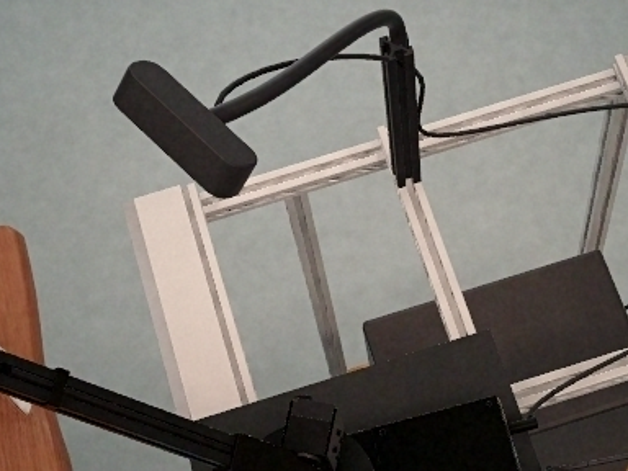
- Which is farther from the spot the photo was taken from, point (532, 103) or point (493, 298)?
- Point (493, 298).
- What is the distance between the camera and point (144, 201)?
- Approx. 1.18 m.
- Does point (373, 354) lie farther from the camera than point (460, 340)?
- Yes.
